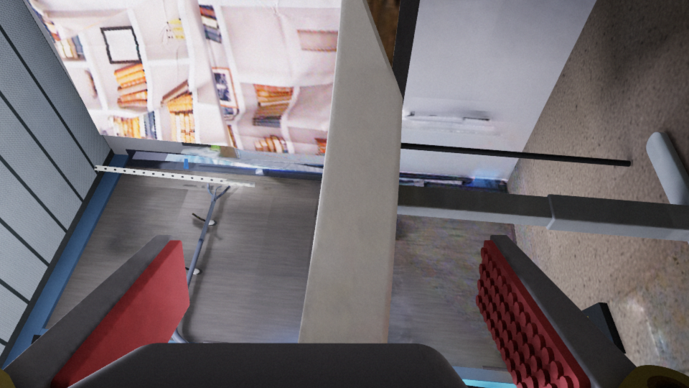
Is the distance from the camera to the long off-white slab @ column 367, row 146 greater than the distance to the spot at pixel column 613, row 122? Nope.
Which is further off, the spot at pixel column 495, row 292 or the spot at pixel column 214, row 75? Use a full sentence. Depth comparison of the spot at pixel column 495, row 292 and the spot at pixel column 214, row 75: the farther is the spot at pixel column 214, row 75.
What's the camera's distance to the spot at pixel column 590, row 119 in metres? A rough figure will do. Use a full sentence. The z-distance from the camera to the spot at pixel column 590, row 119 is 1.8 m.
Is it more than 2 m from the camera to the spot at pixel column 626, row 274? Nope.
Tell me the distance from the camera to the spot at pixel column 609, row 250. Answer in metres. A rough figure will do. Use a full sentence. Seen from the camera, the spot at pixel column 609, row 250 lies at a depth of 1.6 m.
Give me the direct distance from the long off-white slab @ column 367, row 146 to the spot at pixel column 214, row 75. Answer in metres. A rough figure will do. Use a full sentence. In the real scene, the long off-white slab @ column 367, row 146 and the spot at pixel column 214, row 75 are separated by 1.3 m, point to point.
